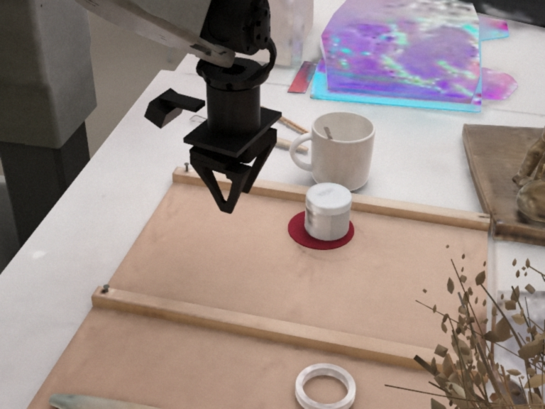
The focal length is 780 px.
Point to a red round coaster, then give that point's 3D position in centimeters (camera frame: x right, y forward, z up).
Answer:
(299, 231), at (3.6, 104.4, -3.6)

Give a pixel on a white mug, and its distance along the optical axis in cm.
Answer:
(334, 161), 109.6 cm

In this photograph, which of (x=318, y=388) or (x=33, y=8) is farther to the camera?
(x=33, y=8)

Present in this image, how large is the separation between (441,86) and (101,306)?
757mm

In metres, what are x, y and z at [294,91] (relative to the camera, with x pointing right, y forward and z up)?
(0.039, 1.387, 0.202)

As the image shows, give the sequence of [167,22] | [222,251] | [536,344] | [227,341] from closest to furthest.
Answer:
[536,344], [167,22], [227,341], [222,251]

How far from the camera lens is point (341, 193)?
1.023 m

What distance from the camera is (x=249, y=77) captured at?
789mm

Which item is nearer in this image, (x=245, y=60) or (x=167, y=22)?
(x=167, y=22)

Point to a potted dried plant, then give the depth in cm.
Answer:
(450, 380), 38.0 cm

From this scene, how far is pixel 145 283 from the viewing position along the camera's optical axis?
0.956 meters

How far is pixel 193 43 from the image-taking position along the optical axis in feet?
2.399

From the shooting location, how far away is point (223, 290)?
94.7 centimetres

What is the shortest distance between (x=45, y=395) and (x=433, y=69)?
3.049ft

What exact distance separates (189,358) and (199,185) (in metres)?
0.339

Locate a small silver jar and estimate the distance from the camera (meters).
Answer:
[340, 228], 1.019 meters

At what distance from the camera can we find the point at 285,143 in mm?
1224

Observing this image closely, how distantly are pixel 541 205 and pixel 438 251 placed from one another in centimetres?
14.5

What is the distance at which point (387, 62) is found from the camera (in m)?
1.453

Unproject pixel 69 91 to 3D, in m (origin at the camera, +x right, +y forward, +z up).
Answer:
(-0.346, 1.326, 0.192)

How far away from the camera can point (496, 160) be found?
1.162 metres
